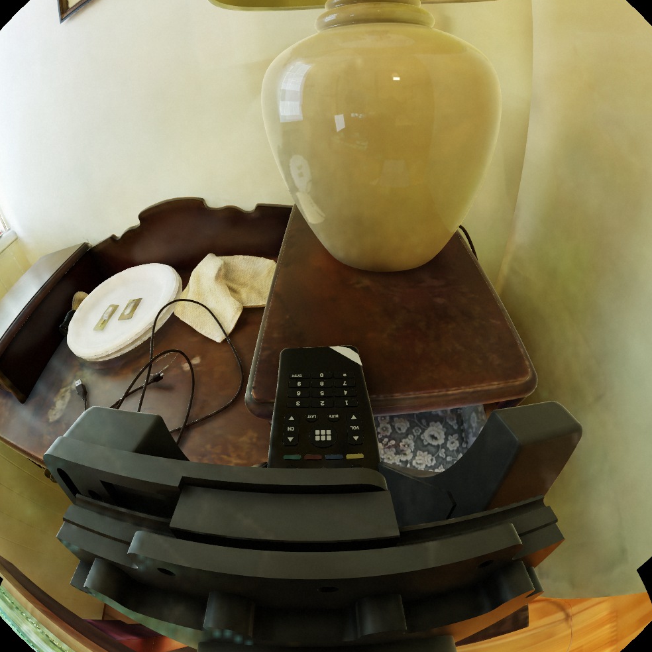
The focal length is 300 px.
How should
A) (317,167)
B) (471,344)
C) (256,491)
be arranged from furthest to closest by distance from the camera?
(471,344)
(317,167)
(256,491)

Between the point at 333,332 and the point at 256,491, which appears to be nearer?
the point at 256,491

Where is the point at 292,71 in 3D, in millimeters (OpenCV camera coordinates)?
(-24, -180, 161)

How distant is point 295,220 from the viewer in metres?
0.417

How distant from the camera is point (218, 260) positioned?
50.6 cm

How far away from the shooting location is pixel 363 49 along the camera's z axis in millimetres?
135

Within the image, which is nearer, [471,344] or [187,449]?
[471,344]

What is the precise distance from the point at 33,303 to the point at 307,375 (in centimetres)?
60.4

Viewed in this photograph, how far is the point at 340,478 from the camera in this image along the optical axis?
0.037 m

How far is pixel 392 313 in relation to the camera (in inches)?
10.34

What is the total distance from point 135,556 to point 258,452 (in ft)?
1.012

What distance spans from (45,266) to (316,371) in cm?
75.6

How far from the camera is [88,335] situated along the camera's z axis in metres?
0.446

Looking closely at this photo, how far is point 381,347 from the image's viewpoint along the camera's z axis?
0.778 feet

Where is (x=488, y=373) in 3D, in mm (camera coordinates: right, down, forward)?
(123, 36, 206)

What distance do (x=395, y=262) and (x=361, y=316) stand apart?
0.068m

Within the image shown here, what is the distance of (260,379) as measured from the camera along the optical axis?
22.8cm
